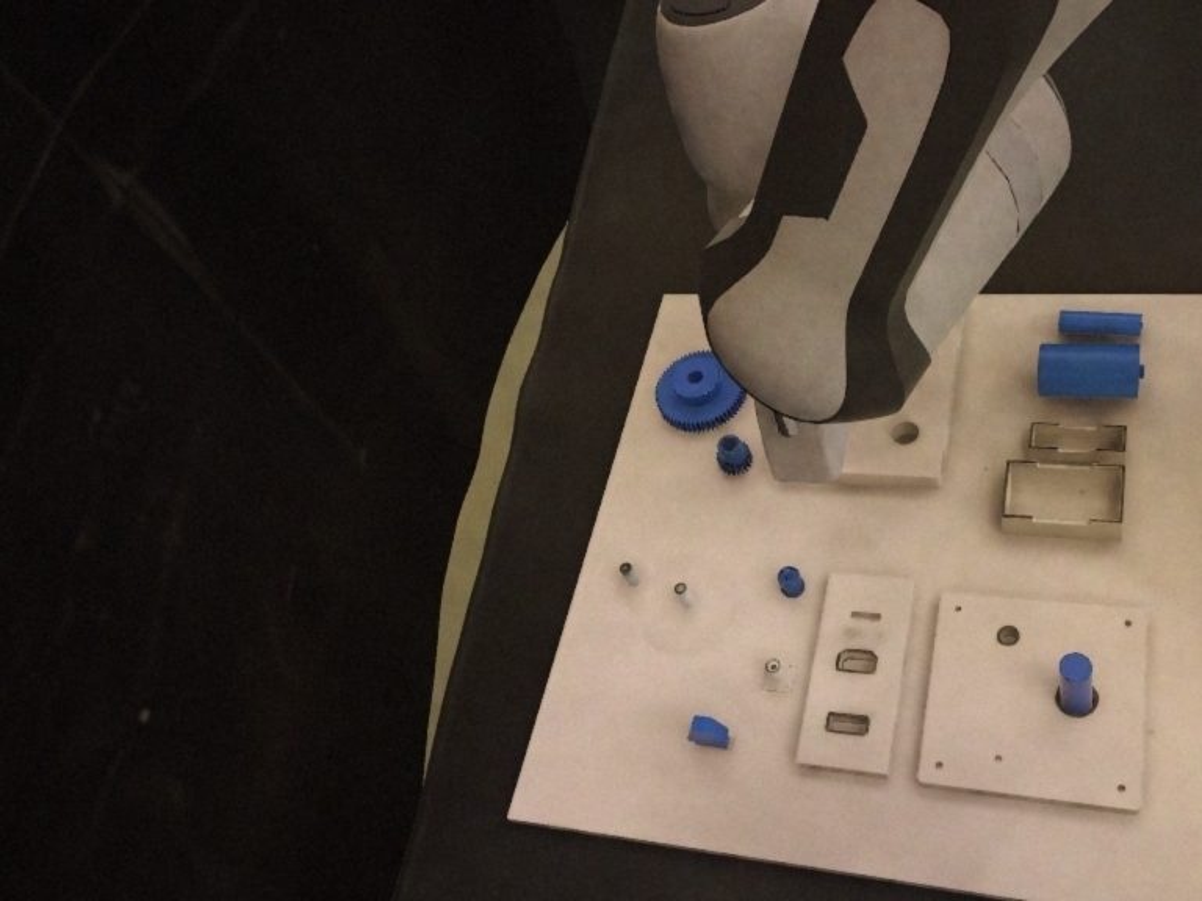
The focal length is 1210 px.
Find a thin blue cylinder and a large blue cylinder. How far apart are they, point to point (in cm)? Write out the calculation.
Thin blue cylinder: pixel (1082, 326), depth ≈ 75.7 cm
Large blue cylinder: pixel (1121, 376), depth ≈ 71.1 cm
Offset in the image plane ≈ 3.5 cm
Depth offset = 75.7 − 71.1 = 4.6 cm
Total distance = √(offset in the image plane² + depth offset²) = √(3.5² + 4.6²) = 5.8 cm
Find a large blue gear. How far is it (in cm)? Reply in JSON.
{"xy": [683, 391], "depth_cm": 79.6}
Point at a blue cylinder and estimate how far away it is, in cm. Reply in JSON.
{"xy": [1072, 701], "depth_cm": 61.6}
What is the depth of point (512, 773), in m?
0.705
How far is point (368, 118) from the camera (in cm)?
153.2
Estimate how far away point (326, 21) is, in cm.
142.7
